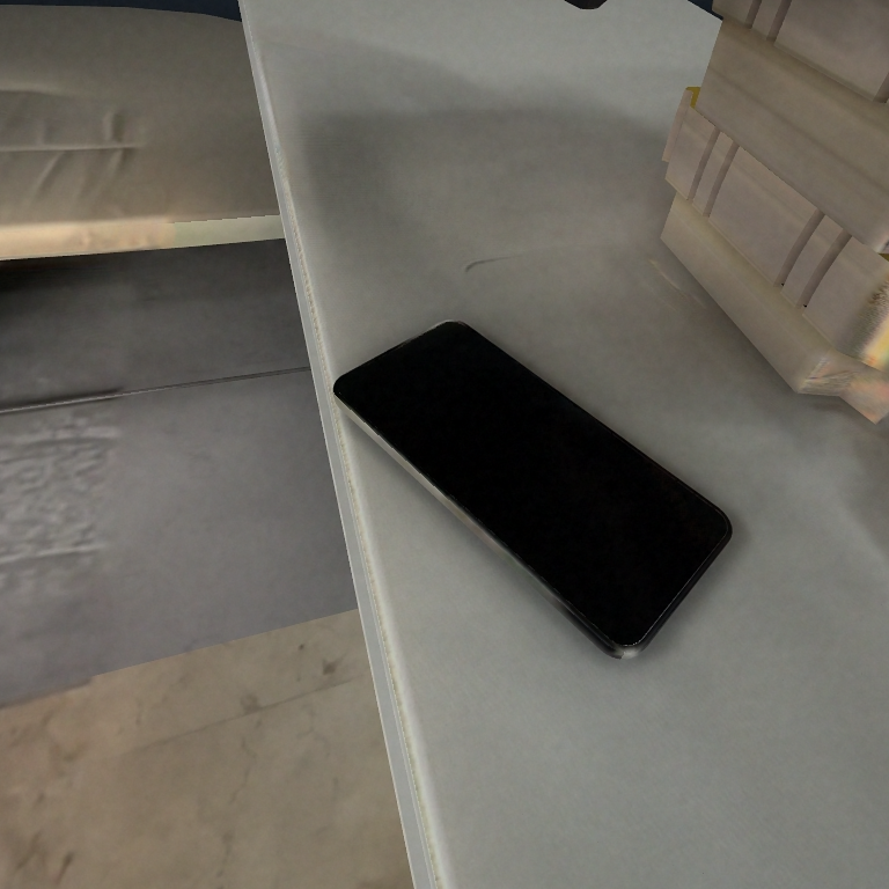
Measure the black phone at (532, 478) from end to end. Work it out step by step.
Real span ≈ 16.9 cm
Edge pixels: (376, 356), (685, 598)
Apparent span = √((685 − 376)² + (598 − 356)²) = 392 px
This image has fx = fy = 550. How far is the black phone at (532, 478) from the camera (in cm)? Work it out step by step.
Distance = focal length × real span ÷ apparent span = 550 × 16.9 ÷ 392 = 23.7 cm
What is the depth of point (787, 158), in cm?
26.0
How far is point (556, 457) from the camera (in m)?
0.231
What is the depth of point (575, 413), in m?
0.248
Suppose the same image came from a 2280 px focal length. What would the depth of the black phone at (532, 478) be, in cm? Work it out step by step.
Distance = focal length × real span ÷ apparent span = 2280 × 16.9 ÷ 392 = 98.3 cm
